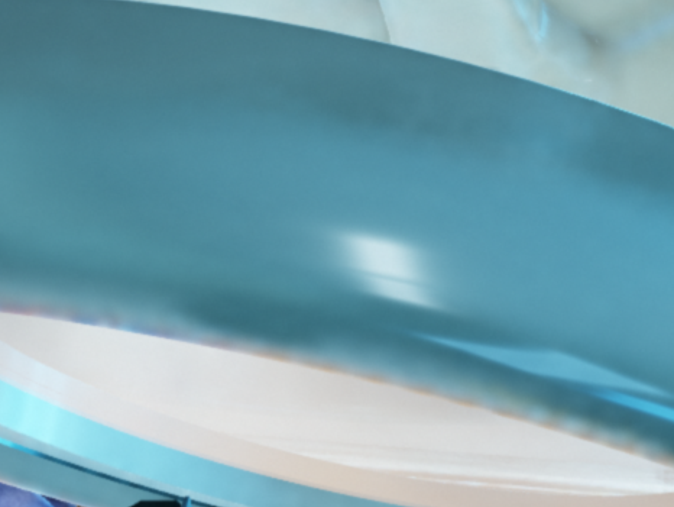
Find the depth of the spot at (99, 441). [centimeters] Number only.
24.8
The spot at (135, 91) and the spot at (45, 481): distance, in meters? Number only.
0.200
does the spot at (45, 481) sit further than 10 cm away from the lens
Yes
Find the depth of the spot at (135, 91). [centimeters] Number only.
8.0
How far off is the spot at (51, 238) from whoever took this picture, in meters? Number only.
0.080
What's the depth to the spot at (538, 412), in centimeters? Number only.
8.3
